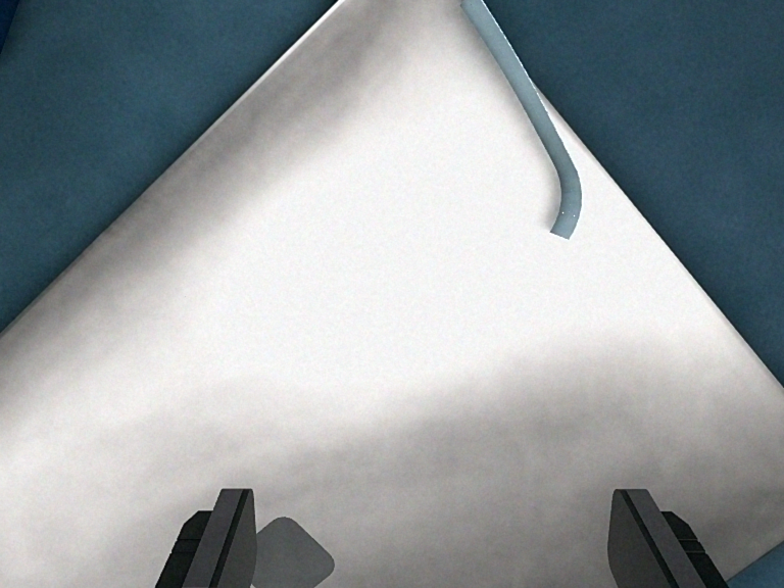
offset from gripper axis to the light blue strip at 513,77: right by 2 cm, up by 10 cm
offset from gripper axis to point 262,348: left by 5 cm, up by 3 cm
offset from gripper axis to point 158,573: left by 8 cm, down by 5 cm
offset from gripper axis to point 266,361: left by 5 cm, up by 2 cm
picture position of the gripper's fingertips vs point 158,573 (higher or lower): higher
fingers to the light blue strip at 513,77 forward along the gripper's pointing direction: 4 cm
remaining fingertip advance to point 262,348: 4 cm
